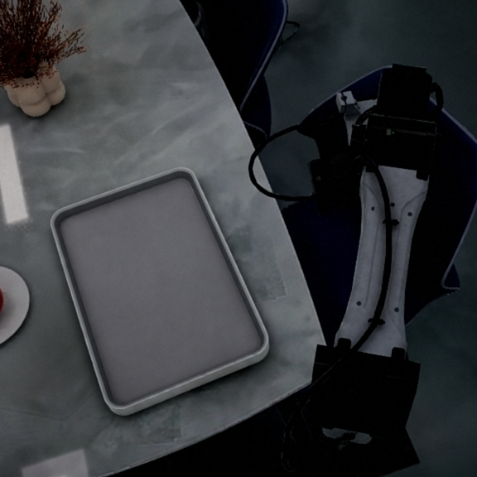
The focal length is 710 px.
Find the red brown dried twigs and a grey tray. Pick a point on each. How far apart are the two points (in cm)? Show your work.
Red brown dried twigs: pixel (21, 67), depth ≈ 128.1 cm
Grey tray: pixel (149, 231), depth ≈ 122.7 cm
Difference in the image plane ≈ 38.4 cm
Depth difference = 128.1 - 122.7 = 5.4 cm
Total distance = sqrt(difference in the image plane^2 + depth difference^2) = sqrt(38.4^2 + 5.4^2) = 38.8 cm
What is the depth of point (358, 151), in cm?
69.7
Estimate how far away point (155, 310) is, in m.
1.147
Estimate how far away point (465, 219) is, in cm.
123.8
